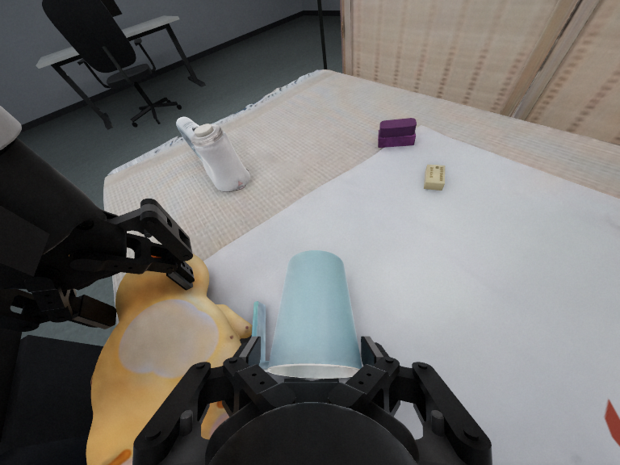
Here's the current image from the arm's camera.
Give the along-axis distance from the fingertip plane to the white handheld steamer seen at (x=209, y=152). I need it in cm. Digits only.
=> 14.4
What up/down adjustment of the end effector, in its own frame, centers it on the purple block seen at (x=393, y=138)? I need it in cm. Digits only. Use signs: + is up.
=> 28.0
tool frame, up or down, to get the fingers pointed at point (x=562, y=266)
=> up
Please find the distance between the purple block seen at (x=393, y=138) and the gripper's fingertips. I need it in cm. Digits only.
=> 36.3
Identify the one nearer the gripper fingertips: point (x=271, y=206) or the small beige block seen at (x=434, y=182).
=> point (x=271, y=206)
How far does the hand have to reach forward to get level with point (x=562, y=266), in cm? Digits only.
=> 3.7
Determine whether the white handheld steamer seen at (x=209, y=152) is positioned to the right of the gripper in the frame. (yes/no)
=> No
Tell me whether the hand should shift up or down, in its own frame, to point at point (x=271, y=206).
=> up
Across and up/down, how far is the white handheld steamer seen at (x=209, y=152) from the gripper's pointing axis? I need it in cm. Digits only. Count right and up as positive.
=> (-16.5, 23.9)
